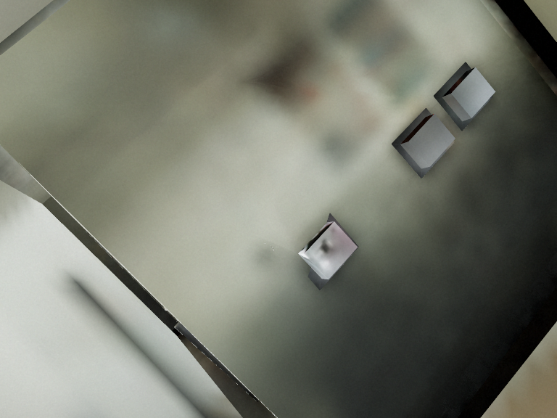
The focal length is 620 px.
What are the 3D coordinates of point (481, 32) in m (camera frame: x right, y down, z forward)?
(1.049, -0.914, 3.213)

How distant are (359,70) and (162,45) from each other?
0.935 metres

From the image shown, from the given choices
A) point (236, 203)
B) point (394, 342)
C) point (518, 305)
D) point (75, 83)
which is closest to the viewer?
point (75, 83)

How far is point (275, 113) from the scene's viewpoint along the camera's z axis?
283.0cm

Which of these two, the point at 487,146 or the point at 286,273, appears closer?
the point at 286,273

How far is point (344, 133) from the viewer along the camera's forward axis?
2.930 meters

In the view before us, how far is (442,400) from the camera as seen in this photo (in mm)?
2997

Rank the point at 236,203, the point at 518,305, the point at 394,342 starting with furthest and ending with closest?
the point at 518,305
the point at 394,342
the point at 236,203

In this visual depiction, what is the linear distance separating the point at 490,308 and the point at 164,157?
177.1 centimetres

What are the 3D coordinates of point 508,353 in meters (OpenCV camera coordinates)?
(1.154, 0.725, 3.111)

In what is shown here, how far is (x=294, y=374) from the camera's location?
9.097 ft

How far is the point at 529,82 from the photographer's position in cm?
328.8

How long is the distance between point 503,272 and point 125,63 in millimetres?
2089

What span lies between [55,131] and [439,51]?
1878 millimetres

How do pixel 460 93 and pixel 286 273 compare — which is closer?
pixel 286 273

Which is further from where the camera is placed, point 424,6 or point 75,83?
point 424,6

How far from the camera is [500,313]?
3134 millimetres

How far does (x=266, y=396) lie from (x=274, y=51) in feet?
5.080

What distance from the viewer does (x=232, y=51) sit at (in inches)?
109.66

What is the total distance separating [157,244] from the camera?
8.607 ft

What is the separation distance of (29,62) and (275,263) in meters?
1.326

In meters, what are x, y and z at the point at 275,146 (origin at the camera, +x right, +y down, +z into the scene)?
(-0.012, -0.285, 2.819)

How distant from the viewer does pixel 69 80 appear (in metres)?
2.558
